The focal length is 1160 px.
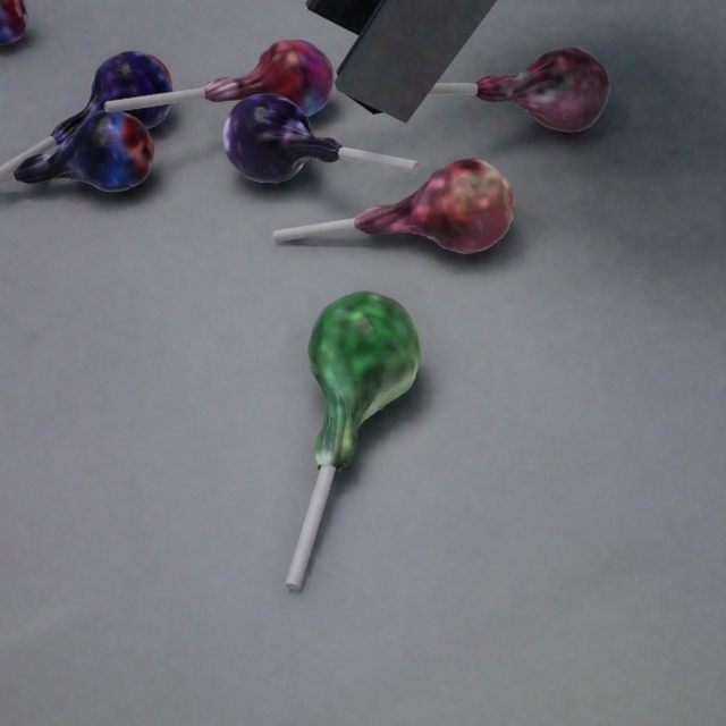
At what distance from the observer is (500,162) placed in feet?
1.229

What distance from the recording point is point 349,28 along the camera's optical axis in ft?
1.175

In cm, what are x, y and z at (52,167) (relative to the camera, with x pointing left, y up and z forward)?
(10.0, 6.3, 37.5)

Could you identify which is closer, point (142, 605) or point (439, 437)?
point (142, 605)

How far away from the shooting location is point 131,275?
0.349m

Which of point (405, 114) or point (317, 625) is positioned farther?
point (405, 114)

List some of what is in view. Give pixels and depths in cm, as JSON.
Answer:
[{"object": "pink lollipop", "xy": [548, 84], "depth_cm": 36.6}, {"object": "green lollipop", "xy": [354, 382], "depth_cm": 28.2}, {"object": "purple lollipop", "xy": [255, 148], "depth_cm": 35.8}]

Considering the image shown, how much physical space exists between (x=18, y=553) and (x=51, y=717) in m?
0.047

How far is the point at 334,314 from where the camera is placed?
28.6cm

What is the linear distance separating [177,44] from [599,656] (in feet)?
1.007

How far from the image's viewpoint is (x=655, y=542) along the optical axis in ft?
0.855

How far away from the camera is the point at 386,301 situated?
289 mm

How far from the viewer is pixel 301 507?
277 millimetres

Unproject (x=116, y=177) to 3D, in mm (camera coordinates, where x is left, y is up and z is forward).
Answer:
(78, 59, 367)

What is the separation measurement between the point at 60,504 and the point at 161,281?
8.6 cm

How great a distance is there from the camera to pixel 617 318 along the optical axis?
0.316 m

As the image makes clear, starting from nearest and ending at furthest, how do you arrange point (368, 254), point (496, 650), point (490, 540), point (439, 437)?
point (496, 650) → point (490, 540) → point (439, 437) → point (368, 254)
